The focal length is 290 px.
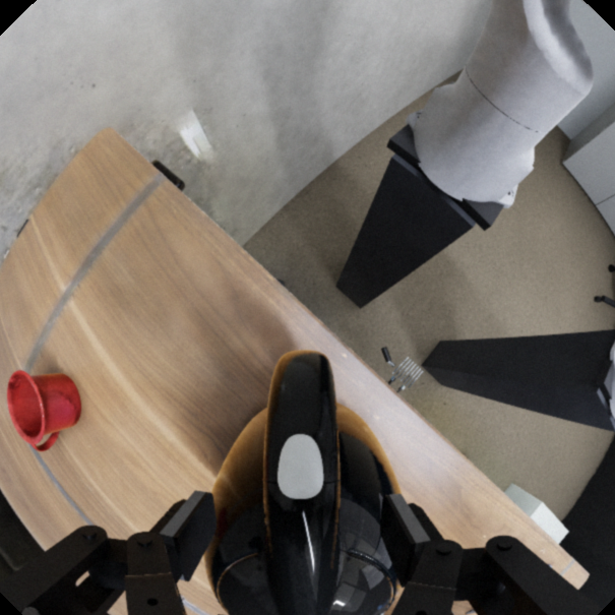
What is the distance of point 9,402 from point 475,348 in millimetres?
1119

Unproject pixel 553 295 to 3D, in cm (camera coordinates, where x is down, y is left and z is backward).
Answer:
(-7.7, -136.5, -118.1)

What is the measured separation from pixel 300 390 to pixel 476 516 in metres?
0.36

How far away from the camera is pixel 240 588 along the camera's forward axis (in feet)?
0.27

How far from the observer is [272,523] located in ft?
0.29

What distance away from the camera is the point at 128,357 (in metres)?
0.30

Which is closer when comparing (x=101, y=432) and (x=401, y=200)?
(x=101, y=432)

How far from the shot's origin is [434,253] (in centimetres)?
44.1

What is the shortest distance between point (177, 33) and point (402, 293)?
116.9 cm

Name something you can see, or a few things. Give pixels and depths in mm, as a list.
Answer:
- red cup (54, 397): 241 mm

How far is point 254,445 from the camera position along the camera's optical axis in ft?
0.59

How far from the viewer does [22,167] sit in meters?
0.26

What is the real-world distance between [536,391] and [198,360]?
66.1cm

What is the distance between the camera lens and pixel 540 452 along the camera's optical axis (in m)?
1.07

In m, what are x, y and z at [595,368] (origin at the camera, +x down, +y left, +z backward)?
(0.104, -0.512, -0.317)

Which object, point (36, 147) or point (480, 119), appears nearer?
point (480, 119)

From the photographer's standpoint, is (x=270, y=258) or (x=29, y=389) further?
(x=270, y=258)

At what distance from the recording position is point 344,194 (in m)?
1.25
